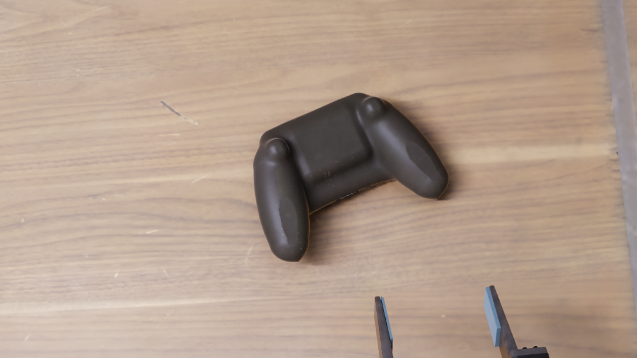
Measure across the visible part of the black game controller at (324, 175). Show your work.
True size: about 15.0 cm
Edge pixels: (256, 207), (421, 132)
Size in pixels = sqrt((421 - 256)^2 + (207 - 132)^2) = 181 px
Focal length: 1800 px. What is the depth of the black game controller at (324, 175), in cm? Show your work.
Depth = focal length * true size / size in pixels = 1800 * 15.0 / 181 = 149.2 cm
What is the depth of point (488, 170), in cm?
150.1
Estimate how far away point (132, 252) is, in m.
1.494
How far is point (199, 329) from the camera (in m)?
1.474
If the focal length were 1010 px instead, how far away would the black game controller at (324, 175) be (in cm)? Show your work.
Depth = focal length * true size / size in pixels = 1010 * 15.0 / 181 = 83.7 cm
